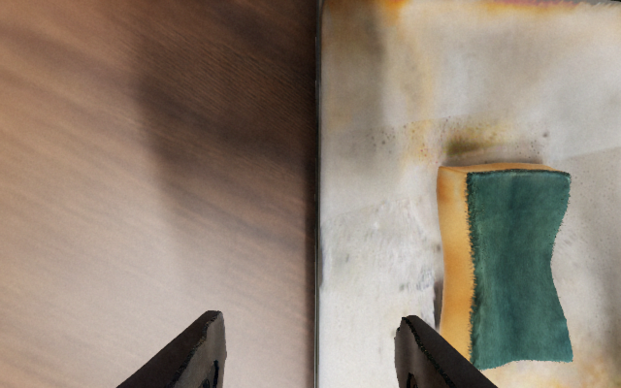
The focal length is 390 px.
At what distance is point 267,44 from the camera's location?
183 mm

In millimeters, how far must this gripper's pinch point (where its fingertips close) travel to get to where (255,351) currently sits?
100

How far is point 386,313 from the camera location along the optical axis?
18.3 cm

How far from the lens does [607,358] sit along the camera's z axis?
20.3 centimetres

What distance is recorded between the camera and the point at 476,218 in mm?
165

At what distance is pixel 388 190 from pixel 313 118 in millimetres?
50

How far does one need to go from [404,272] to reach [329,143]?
70 millimetres

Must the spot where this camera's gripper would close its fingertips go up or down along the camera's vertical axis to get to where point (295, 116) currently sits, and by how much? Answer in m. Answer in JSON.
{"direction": "up", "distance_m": 0.071}

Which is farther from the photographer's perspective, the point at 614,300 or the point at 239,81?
the point at 614,300

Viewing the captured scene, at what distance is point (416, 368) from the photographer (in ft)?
0.26

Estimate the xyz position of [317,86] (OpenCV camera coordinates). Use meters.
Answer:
(0.003, -0.039, 0.142)

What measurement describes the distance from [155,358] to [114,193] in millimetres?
123

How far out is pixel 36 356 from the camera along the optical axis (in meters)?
0.17

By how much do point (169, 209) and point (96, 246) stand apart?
0.04 m

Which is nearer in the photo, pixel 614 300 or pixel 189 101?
pixel 189 101

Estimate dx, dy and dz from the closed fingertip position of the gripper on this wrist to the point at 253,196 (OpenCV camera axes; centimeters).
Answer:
(-2.7, -3.3, 8.7)

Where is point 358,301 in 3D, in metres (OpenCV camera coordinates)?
(0.022, 0.050, 0.180)

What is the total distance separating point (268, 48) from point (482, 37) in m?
0.10

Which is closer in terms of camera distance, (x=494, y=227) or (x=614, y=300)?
(x=494, y=227)

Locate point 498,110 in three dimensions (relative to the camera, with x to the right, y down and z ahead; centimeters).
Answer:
(9.2, -4.1, 19.1)

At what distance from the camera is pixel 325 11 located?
0.17 meters

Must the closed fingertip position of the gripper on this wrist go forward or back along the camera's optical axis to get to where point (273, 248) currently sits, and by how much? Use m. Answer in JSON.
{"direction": "forward", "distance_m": 0.089}

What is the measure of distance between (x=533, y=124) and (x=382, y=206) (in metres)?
0.09

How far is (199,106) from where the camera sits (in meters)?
0.18

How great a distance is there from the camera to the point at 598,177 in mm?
201
